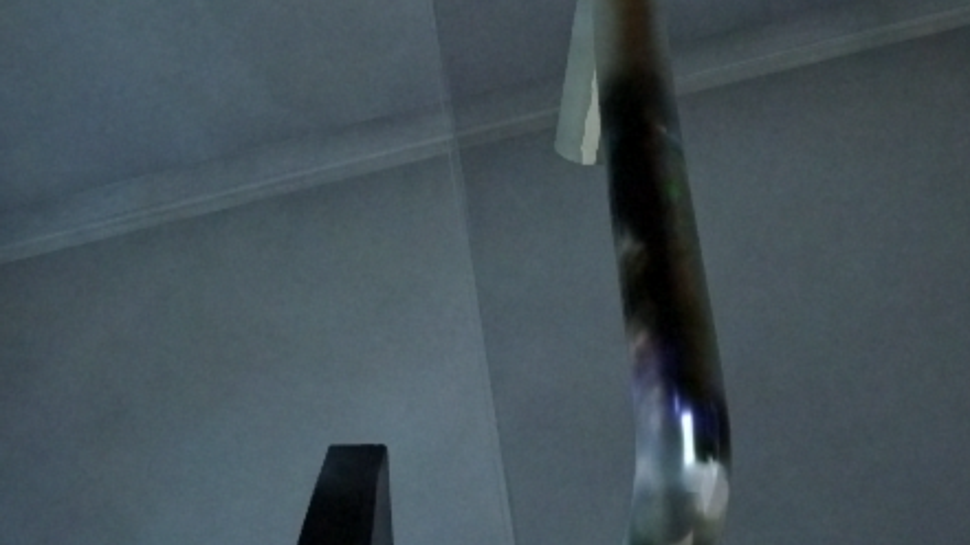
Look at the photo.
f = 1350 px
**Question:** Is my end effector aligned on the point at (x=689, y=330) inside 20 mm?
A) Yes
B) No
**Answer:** B

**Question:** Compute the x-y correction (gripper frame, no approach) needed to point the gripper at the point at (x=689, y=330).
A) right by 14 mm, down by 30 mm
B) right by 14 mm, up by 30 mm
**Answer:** A

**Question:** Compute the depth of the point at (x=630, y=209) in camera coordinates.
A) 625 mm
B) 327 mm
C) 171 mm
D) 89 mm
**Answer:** B

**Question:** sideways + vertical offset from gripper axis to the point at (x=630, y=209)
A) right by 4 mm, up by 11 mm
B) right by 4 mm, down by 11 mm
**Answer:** B

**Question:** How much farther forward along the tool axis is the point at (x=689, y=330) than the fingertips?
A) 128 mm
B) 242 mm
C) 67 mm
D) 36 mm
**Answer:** A

